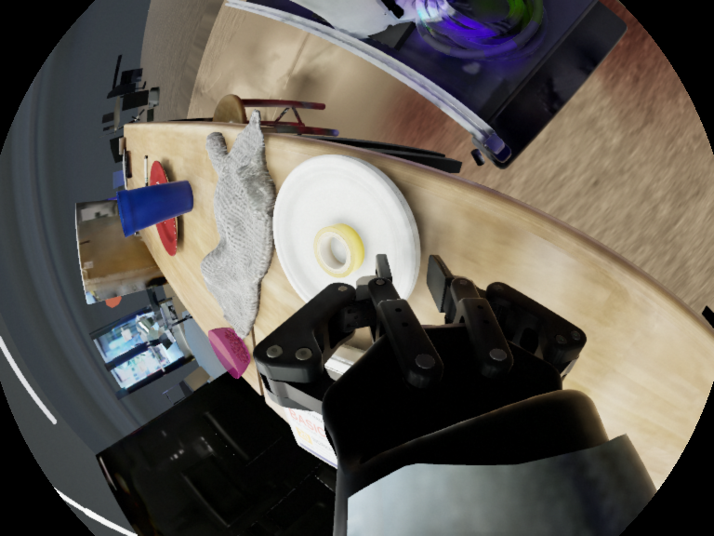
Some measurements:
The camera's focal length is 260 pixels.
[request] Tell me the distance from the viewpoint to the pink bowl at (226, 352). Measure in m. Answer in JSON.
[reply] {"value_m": 0.526}
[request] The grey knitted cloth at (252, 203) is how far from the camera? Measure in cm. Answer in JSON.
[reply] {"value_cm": 25.4}
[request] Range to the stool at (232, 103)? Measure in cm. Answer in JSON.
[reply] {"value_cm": 75.2}
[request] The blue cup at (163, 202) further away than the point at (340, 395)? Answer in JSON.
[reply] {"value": true}
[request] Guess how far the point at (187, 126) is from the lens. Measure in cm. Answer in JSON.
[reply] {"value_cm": 36.8}
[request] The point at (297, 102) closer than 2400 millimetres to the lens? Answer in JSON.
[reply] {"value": true}
